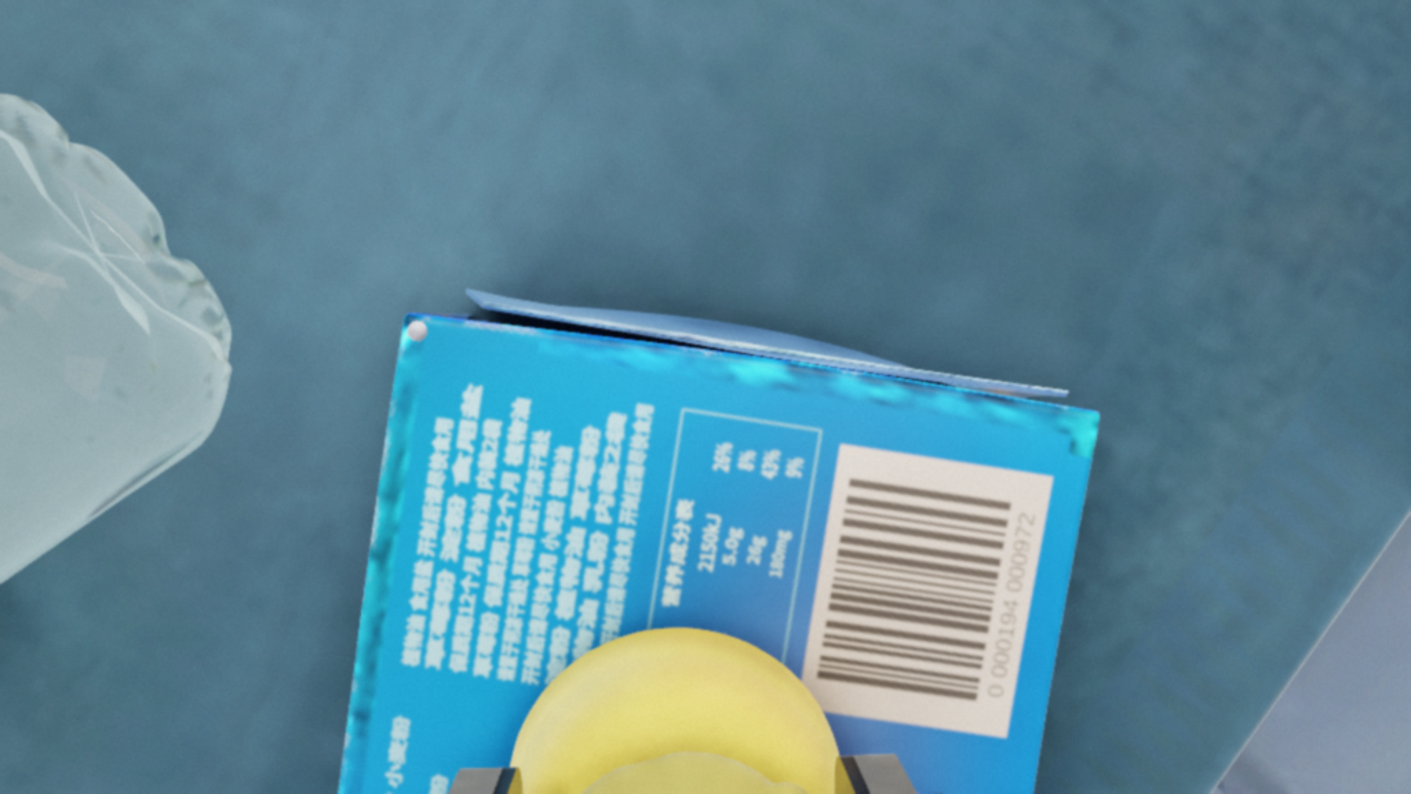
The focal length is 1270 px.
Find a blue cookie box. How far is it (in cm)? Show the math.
Position in the image: (983, 494)
Edge pixels: (370, 536), (1060, 626)
Size in pixels = sqrt((1060 - 370)^2 + (626 - 536)^2) = 696 px
Actual size ≈ 9.6 cm
Distance from the camera = focal length * actual size / size in pixels = 1270 * 9.6 / 696 = 17.5 cm
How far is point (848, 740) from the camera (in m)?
0.177
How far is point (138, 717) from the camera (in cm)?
22.1
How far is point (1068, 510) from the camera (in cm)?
17.5
